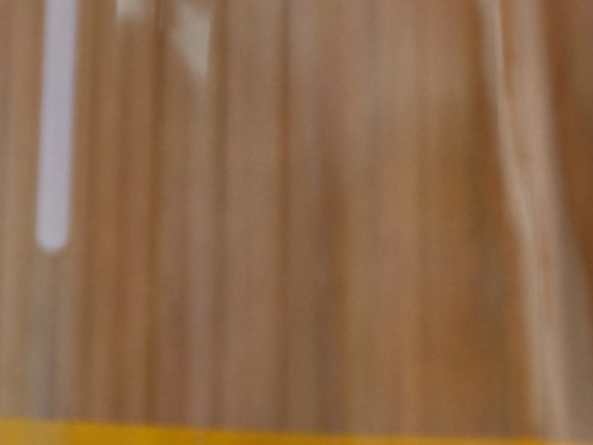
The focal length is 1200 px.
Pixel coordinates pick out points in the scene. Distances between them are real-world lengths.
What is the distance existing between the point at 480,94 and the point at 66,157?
2.6 centimetres

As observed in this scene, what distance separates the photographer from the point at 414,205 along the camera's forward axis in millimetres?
71

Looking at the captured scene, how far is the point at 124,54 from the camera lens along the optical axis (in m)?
0.069

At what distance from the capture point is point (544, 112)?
8.2 cm

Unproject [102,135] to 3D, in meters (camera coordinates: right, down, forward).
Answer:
(-0.011, -0.005, 0.068)

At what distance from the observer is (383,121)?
2.80 inches

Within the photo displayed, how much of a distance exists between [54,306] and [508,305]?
27 millimetres

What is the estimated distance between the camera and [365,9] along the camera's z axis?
0.237ft

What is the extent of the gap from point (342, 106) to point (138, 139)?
1.2 cm

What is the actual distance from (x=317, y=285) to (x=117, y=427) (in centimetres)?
1.4

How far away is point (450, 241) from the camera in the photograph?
2.85 inches

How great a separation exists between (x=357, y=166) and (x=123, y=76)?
14 millimetres

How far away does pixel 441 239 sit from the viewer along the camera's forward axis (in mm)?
72

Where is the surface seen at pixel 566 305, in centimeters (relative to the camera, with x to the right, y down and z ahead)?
(1.8, 0.5, 8.0)

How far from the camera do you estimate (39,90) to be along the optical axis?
0.230 ft

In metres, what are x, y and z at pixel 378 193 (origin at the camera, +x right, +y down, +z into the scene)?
(0.005, -0.002, 0.070)

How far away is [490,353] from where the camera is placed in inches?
2.85
